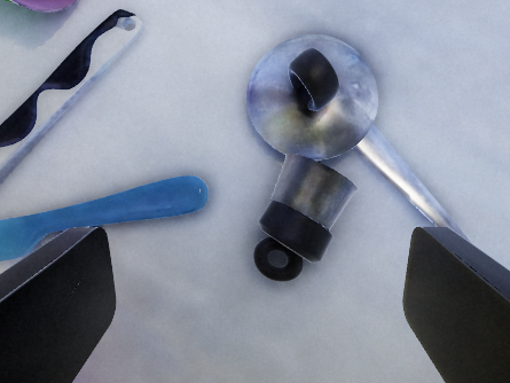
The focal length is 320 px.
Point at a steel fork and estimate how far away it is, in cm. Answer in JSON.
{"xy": [389, 163], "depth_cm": 18.7}
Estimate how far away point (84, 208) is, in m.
0.176
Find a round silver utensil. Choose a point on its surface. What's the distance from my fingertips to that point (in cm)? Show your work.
Where the fingertips would meet: pixel (258, 256), depth ~ 7.3 cm
Round silver utensil: pixel (334, 102), depth ~ 17.7 cm
Ahead = object depth - fingertip depth = 17.7 - 7.3 = 10.4 cm
Right of the fingertips ~ 4.1 cm
Down from the fingertips ~ -6.0 cm
Total distance = sqrt(ahead**2 + right**2 + down**2) = sqrt(10.4**2 + 4.1**2 + (-6.0)**2) = 12.7 cm
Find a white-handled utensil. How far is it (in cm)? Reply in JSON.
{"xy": [56, 93], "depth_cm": 18.5}
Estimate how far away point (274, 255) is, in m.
0.182
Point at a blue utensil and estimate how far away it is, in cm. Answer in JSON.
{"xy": [164, 201], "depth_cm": 17.6}
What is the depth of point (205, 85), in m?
0.198
